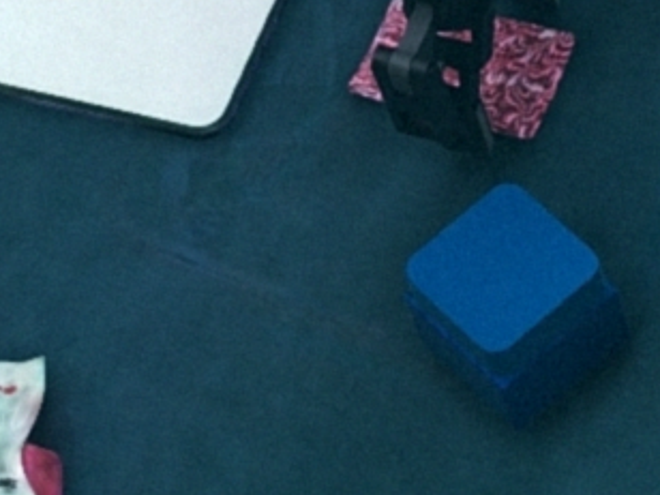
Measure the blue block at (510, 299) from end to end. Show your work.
True size ~ 8.2 cm
Edge pixels: (448, 226), (578, 379)
Size in the image = sqrt((578 - 448)**2 + (379 - 226)**2) = 201 px
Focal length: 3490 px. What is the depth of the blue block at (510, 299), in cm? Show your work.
Distance from the camera = focal length * true size / size in the image = 3490 * 8.2 / 201 = 142.4 cm
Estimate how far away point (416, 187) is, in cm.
149.2
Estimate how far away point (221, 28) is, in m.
1.554
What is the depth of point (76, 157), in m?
1.541
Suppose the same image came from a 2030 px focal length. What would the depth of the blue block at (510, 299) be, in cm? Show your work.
Distance from the camera = focal length * true size / size in the image = 2030 * 8.2 / 201 = 82.8 cm
